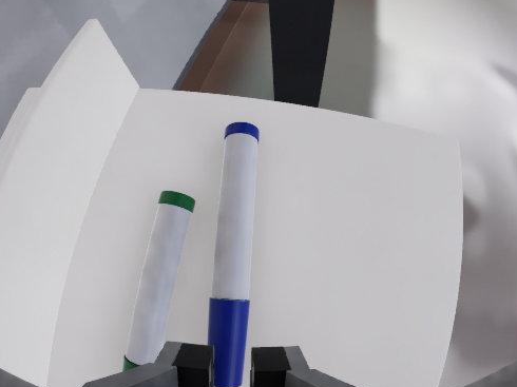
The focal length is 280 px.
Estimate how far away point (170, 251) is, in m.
0.126
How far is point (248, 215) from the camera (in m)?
0.129
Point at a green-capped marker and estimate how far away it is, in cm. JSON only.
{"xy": [176, 207], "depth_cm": 13.2}
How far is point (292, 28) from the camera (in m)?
0.575
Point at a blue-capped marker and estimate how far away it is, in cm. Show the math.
Position in the image: (242, 143)
Opposite edges: (218, 209), (254, 212)
Apparent size = sqrt((254 - 218)^2 + (212 - 209)^2) = 36 px
Real size: about 1.7 cm
Distance from the camera = focal length * real size / apparent size = 280 * 1.7 / 36 = 13.2 cm
